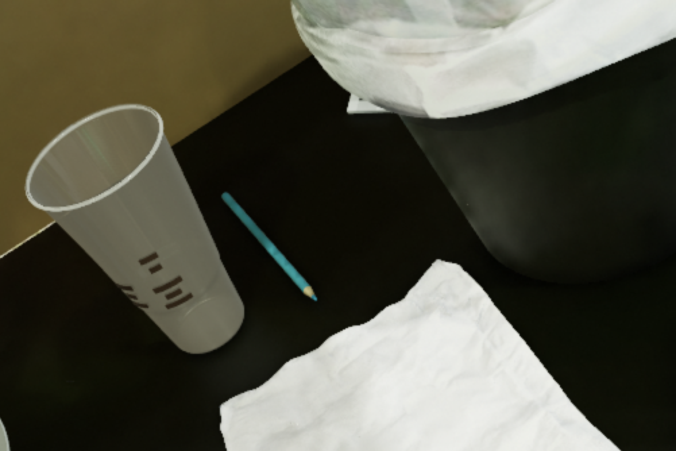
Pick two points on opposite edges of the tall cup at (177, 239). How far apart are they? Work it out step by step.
Actual size ≈ 17.7 cm
Edge pixels: (64, 128), (244, 305)
Apparent size = √((244 − 64)² + (305 − 128)²) = 252 px
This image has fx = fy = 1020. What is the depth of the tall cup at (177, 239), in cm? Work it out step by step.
Distance from the camera = focal length × actual size ÷ apparent size = 1020 × 17.7 ÷ 252 = 71.6 cm
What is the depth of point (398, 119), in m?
0.860
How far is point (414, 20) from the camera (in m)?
0.485
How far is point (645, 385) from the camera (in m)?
0.597
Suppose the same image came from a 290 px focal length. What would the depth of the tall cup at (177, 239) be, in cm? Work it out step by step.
Distance from the camera = focal length × actual size ÷ apparent size = 290 × 17.7 ÷ 252 = 20.4 cm
